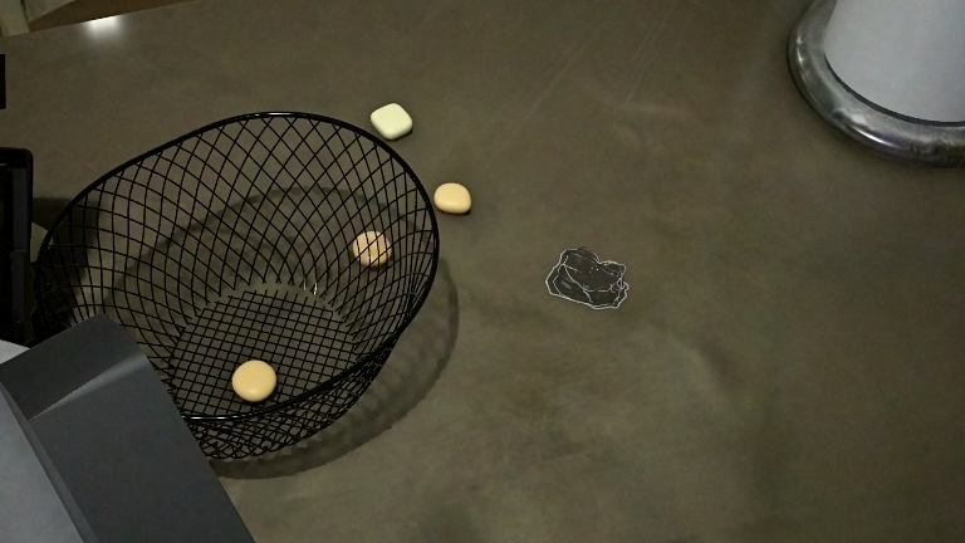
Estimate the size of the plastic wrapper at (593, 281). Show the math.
True span ~ 4.7 cm
Opposite edges: (556, 264), (625, 297)
Span in pixels = sqrt((625 - 556)**2 + (297 - 264)**2) = 76 px
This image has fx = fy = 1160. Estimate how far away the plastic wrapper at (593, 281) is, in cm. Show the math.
Distance = focal length * true span / span in pixels = 1160 * 4.7 / 76 = 71.7 cm
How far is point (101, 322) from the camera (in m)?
0.246
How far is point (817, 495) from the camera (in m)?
0.640
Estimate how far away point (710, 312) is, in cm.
71.0
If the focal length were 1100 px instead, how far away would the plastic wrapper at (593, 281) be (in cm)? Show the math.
Distance = focal length * true span / span in pixels = 1100 * 4.7 / 76 = 68.0 cm
